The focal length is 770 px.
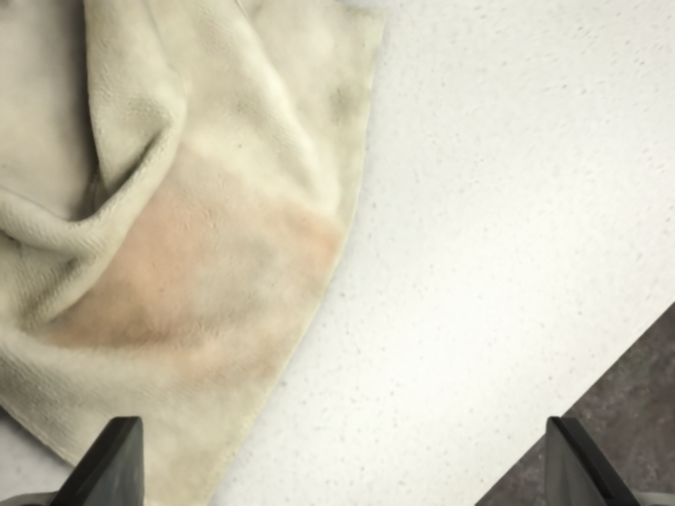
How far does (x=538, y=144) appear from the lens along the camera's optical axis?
47.0 centimetres

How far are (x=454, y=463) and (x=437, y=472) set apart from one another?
11 mm

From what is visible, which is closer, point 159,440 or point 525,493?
point 159,440

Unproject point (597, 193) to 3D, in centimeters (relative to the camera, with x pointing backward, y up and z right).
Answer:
(-48.4, 3.8, 16.4)

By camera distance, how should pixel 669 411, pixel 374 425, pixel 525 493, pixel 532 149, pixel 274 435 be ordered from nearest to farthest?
pixel 274 435 < pixel 374 425 < pixel 532 149 < pixel 525 493 < pixel 669 411

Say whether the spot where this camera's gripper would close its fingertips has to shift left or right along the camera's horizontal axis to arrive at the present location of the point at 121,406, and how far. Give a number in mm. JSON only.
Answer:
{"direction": "left", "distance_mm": 88}

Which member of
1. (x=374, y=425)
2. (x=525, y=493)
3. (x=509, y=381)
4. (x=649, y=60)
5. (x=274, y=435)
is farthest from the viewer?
(x=525, y=493)

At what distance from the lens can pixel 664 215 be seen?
1.669 ft

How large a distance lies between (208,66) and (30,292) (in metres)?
0.131

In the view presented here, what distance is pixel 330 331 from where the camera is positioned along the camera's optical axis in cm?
37.6

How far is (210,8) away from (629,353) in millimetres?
1526

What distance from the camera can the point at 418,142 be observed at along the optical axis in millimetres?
428

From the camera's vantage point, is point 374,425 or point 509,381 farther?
point 509,381

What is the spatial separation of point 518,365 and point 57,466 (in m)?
0.243

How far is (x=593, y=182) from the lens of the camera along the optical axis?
485 millimetres

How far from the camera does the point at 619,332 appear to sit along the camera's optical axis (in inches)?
18.31

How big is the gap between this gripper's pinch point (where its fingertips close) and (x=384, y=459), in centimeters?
20.5

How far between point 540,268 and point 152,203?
8.97 inches

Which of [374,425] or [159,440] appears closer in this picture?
[159,440]

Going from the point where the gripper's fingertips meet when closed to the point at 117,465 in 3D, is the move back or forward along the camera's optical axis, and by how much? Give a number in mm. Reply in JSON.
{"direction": "back", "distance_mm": 33}

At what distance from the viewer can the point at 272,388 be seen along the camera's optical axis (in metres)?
0.351

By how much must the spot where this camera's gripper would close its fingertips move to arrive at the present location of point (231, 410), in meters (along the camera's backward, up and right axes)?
(-0.162, -0.027, -0.048)

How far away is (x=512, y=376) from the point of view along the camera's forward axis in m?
0.420

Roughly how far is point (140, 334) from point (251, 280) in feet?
0.193

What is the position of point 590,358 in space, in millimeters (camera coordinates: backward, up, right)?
(-449, -62, 147)

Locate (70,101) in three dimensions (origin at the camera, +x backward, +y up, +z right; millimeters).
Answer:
(-337, 66, -117)

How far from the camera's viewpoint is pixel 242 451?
1.121 ft
